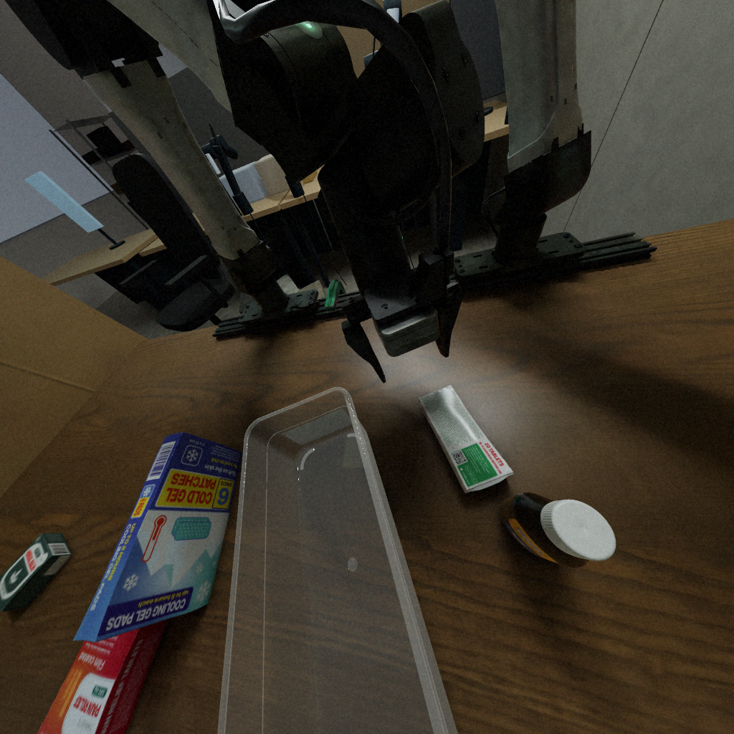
I want to know how far the blue box near column 188, row 520 is from the camera. (in centimeters) Leave out the unit.
25.1

please estimate depth for the white box near column 459, row 447
(in centimeters) Leave out the unit.
24.6

Can you tell how far the clear plastic container near column 350, row 663 is from the camera? (in centimeters) Leave out the unit.
19.4

please estimate depth for the small dark green box near column 21, row 575
(in centimeters) Leave out the unit.
30.1

Kindly provide the distance between the white box near column 459, row 447 and the clear plastic container near column 350, row 663. (in centimeters) Leave out the unit.
21.9

How far back from the lens is the surface at column 470, row 451? (in centimeters) Leave out the unit.
24.0

How far does the surface at column 222, row 535 sit from the blue box near column 188, row 520? (in centimeters) Leave out the unit.
5.6

Roughly how far is the dark bottle near column 530, row 529 from the surface at column 54, row 627 in the actual scene? (in centimeters) Leave out the unit.
58.1

